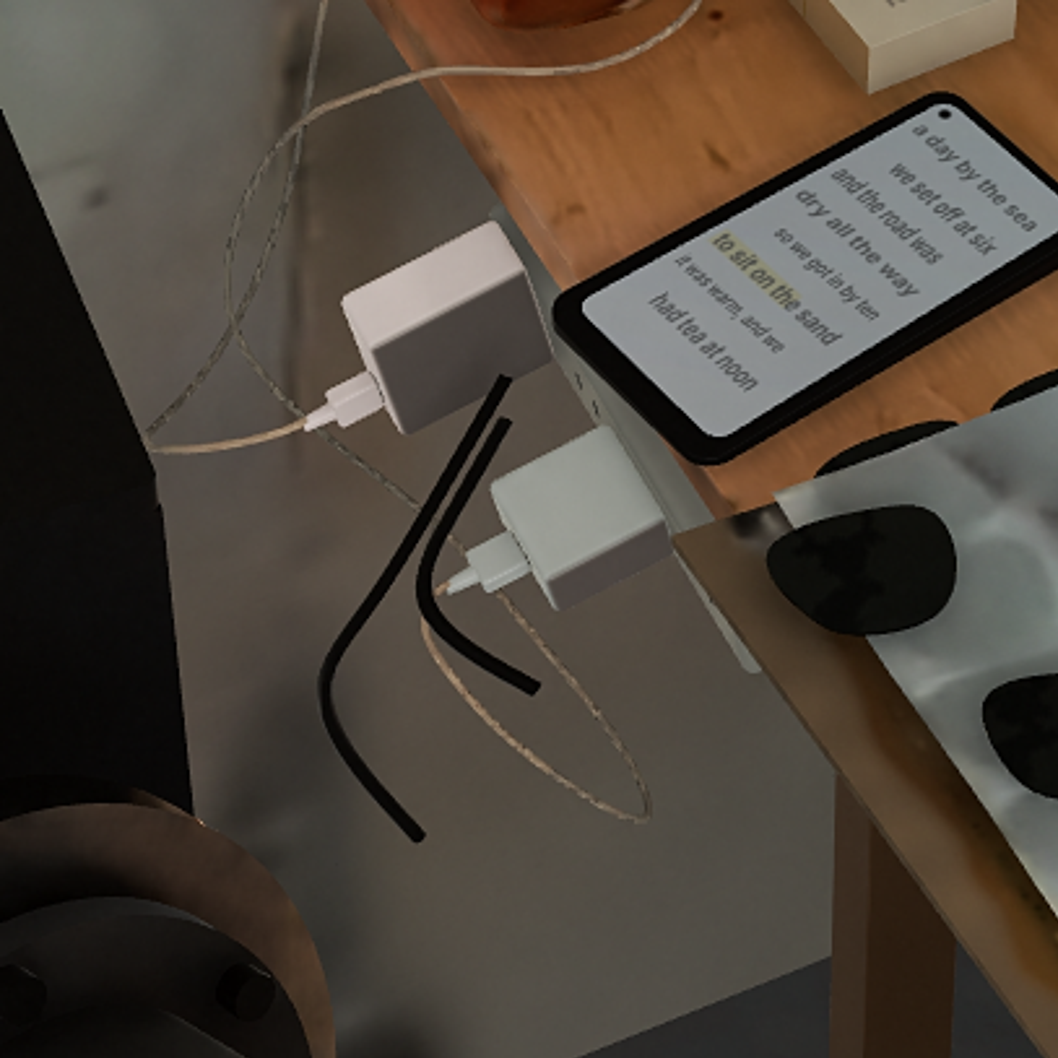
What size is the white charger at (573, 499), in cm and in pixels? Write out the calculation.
Actual size ≈ 4.8 cm
Endpoints: (548, 452), (617, 582)
Size in the image = √((617 − 548)² + (582 − 452)²) = 147 px
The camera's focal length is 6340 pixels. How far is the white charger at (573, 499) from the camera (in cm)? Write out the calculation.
Depth = focal length × actual size / size in the image = 6340 × 4.8 / 147 = 207.0 cm
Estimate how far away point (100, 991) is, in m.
1.184
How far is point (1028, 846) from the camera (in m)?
1.797
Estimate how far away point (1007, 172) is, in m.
2.034
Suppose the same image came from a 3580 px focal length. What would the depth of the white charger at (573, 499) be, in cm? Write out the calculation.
Depth = focal length × actual size / size in the image = 3580 × 4.8 / 147 = 116.9 cm
